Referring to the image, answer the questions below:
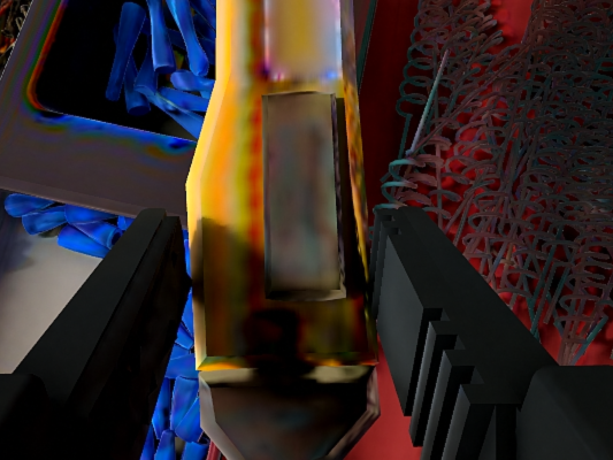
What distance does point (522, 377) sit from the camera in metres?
0.037

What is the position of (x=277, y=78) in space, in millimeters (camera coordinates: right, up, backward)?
(-5, 26, -76)

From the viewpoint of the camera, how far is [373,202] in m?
0.171

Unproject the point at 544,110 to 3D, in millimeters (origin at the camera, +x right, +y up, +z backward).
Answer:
(93, 47, -177)

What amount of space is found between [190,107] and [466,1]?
0.117 m

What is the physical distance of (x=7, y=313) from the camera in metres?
0.155

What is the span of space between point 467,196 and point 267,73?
0.371 ft

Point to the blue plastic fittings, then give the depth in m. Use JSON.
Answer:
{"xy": [186, 116], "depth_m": 0.166}

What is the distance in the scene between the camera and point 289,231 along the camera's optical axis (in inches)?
2.63

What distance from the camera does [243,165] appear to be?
0.072 m

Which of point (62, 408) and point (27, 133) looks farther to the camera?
point (27, 133)

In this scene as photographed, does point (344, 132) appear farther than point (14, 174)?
No

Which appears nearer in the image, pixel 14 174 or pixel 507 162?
pixel 14 174

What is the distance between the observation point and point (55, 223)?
15.8 centimetres

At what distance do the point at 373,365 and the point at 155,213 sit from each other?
0.134 ft

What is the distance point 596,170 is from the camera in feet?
0.563

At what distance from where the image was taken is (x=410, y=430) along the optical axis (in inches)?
1.98

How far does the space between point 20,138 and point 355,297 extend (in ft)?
0.392

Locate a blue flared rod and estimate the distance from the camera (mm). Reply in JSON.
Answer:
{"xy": [128, 27], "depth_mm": 161}
